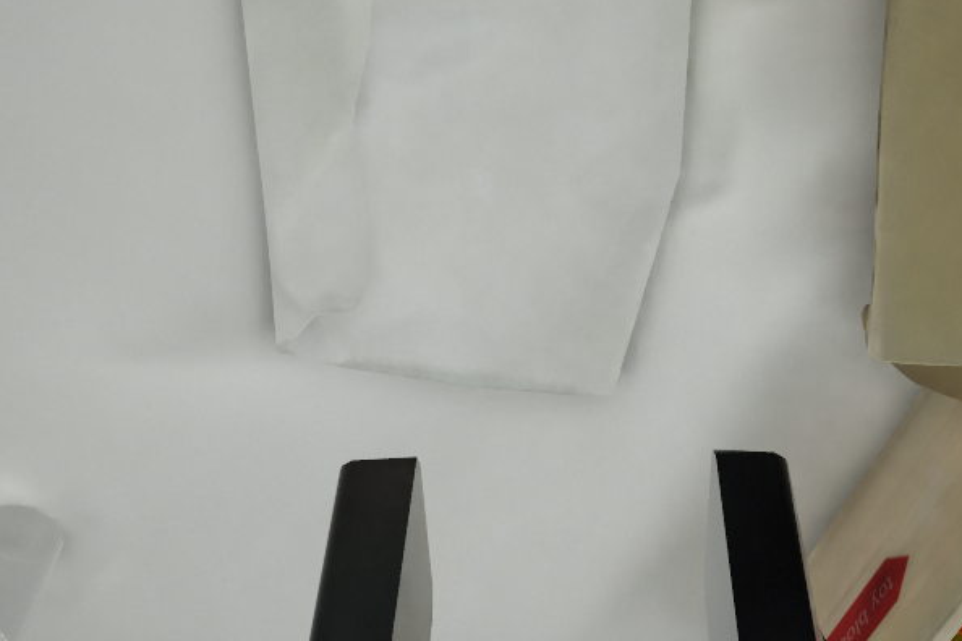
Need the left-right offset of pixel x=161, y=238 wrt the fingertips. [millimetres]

Left: 98 mm.

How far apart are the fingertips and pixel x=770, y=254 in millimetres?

~191 mm.

